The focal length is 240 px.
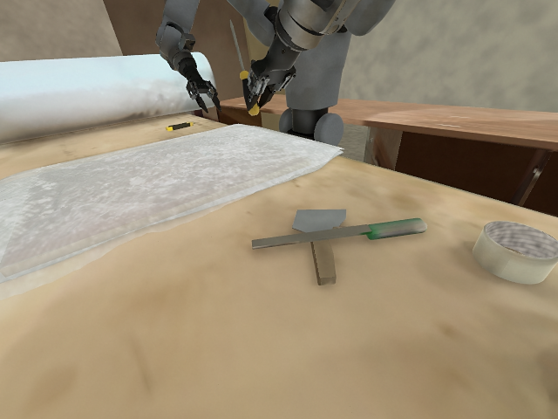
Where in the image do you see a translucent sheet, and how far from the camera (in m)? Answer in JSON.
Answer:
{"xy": [62, 221], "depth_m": 0.451}

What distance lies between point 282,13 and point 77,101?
1296 mm

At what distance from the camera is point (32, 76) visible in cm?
107.1

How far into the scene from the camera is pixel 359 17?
2.199 ft

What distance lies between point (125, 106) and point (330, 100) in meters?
1.09

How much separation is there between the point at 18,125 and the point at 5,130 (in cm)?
5.2

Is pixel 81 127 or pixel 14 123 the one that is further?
pixel 81 127

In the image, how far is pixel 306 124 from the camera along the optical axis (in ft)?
3.21

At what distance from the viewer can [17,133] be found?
3.630 feet

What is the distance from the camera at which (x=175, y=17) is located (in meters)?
0.85

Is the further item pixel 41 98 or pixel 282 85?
pixel 41 98

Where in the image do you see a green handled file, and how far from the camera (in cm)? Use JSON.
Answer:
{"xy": [401, 230], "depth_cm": 39.8}

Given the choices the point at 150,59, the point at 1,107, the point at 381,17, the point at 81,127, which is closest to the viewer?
the point at 381,17

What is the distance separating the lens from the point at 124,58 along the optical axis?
1.27 m

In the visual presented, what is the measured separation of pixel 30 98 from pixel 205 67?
856mm

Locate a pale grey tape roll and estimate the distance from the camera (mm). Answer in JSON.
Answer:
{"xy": [500, 235], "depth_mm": 368}

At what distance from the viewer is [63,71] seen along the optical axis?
1.13 m

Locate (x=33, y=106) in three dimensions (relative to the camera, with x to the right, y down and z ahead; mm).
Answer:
(-1104, -461, 1086)

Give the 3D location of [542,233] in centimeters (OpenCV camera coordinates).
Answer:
(36.3, 3.3, 33.2)

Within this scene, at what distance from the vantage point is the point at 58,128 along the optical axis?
119.2 centimetres
